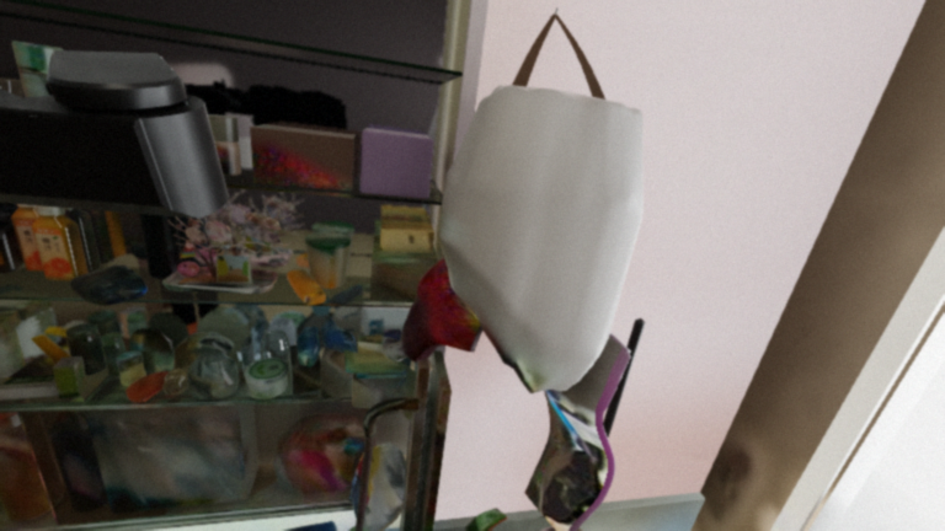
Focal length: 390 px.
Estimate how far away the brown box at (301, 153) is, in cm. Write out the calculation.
True size ≈ 11.9 cm
Opposite edges: (299, 186), (304, 129)
Size in the image = √((304 − 299)² + (186 − 129)²) = 57 px
Depth = focal length × true size / size in the image = 390 × 11.9 / 57 = 81.4 cm
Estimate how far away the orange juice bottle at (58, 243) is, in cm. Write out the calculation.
True size ≈ 13.8 cm
Opposite edges: (52, 216), (68, 279)
Size in the image = √((68 − 52)² + (279 − 216)²) = 65 px
Depth = focal length × true size / size in the image = 390 × 13.8 / 65 = 82.8 cm
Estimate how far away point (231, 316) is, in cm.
103.7
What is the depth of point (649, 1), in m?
0.802
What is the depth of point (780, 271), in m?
1.151
